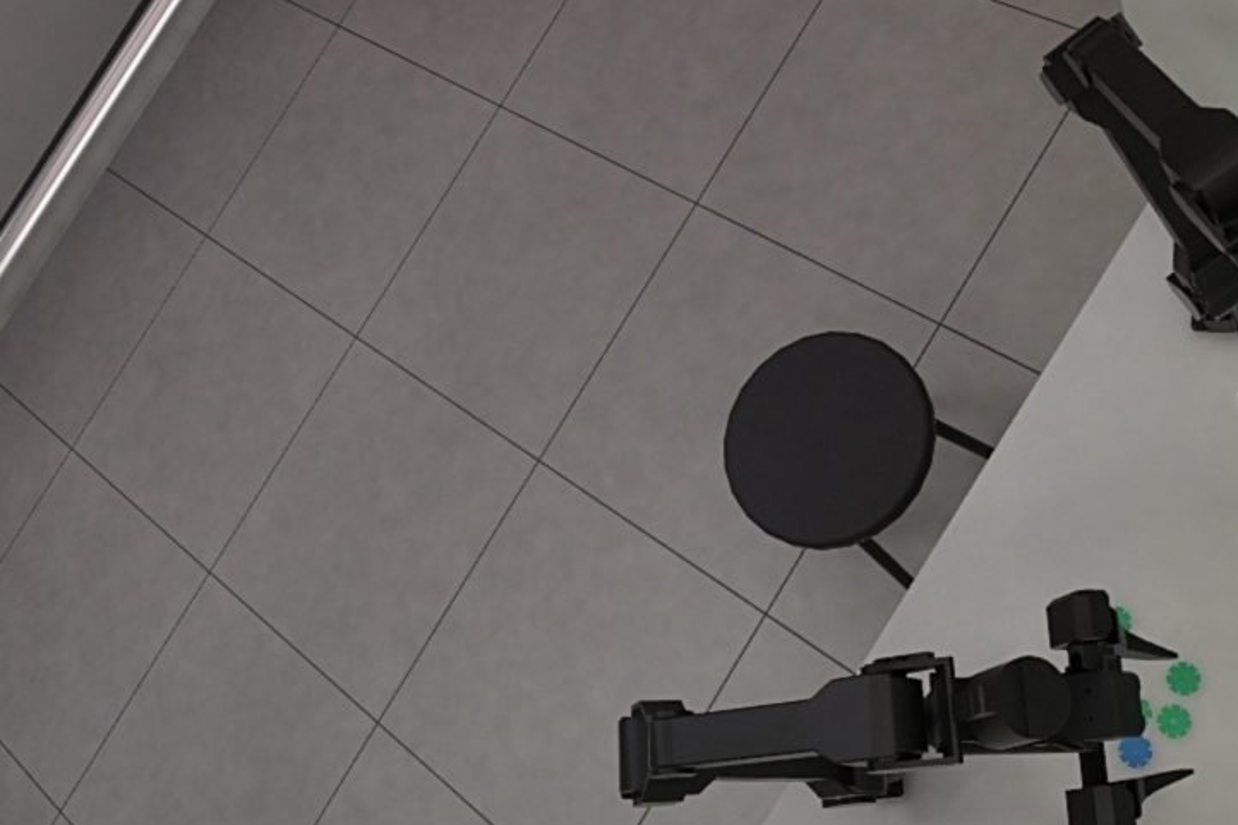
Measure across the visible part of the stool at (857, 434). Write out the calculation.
True size ≈ 30.6 cm
Opposite edges: (789, 545), (905, 358)
Size in the image = √((905 - 789)² + (545 - 358)²) = 220 px
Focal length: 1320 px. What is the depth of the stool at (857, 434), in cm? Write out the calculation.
Depth = focal length × true size / size in the image = 1320 × 30.6 / 220 = 183.6 cm
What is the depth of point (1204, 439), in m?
1.368
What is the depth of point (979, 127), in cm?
242.8
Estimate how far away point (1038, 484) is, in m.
1.424
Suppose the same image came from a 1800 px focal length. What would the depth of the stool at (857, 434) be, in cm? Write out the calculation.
Depth = focal length × true size / size in the image = 1800 × 30.6 / 220 = 250.4 cm
